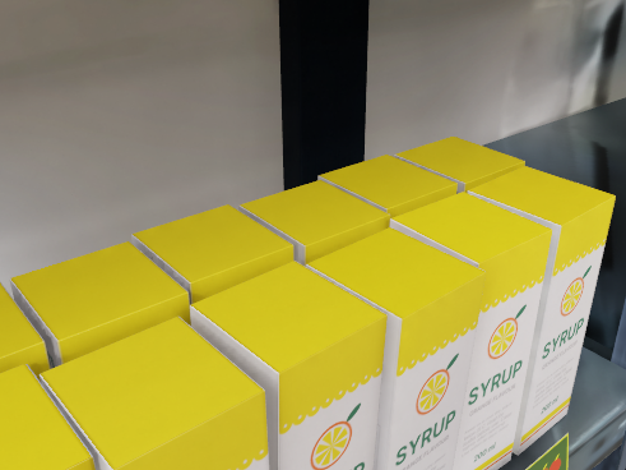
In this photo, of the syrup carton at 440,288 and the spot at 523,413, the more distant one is the spot at 523,413.
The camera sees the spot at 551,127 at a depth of 100 centimetres.
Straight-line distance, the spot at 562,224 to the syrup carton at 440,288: 10 centimetres.
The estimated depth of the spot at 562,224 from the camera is 36 centimetres.
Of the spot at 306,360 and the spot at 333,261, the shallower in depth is the spot at 306,360.
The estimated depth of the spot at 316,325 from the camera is 28 centimetres.
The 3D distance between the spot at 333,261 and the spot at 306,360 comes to 7 centimetres.
